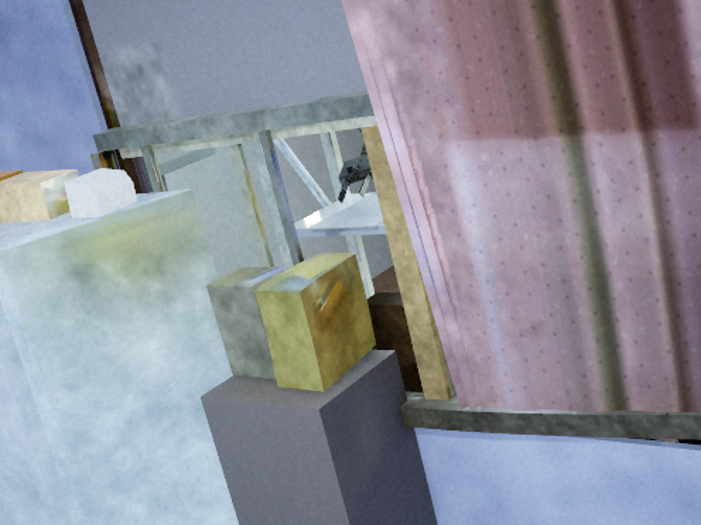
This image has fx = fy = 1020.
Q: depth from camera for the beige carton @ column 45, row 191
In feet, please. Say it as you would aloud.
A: eleven feet
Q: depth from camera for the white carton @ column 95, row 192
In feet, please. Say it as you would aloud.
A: ten feet
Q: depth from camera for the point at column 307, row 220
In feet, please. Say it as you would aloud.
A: twelve feet
